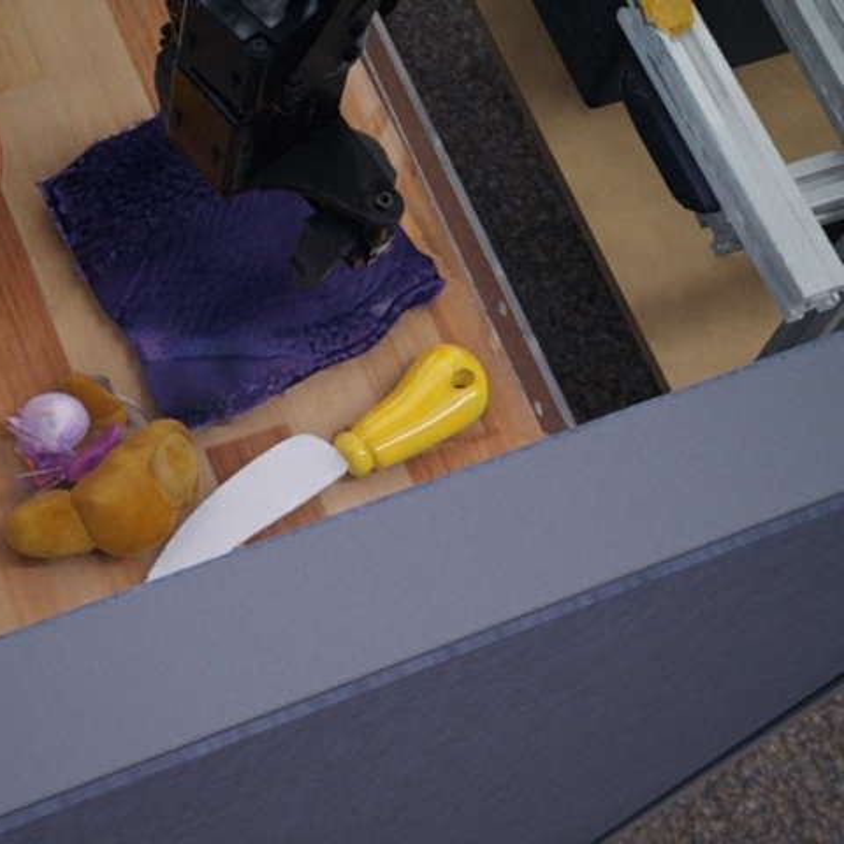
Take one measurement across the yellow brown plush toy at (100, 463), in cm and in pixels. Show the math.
Physical size: about 5.1 cm
Endpoints: (30, 464), (196, 462)
Apparent size = sqrt((196 - 30)^2 + (464 - 462)^2) = 166 px
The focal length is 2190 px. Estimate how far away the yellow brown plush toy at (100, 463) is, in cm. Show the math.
Distance from the camera = focal length * physical size / apparent size = 2190 * 5.1 / 166 = 67.3 cm
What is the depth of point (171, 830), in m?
0.48
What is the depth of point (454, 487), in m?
0.43
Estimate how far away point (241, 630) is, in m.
0.41
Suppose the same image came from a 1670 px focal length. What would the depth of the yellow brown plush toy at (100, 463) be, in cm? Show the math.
Distance from the camera = focal length * physical size / apparent size = 1670 * 5.1 / 166 = 51.3 cm
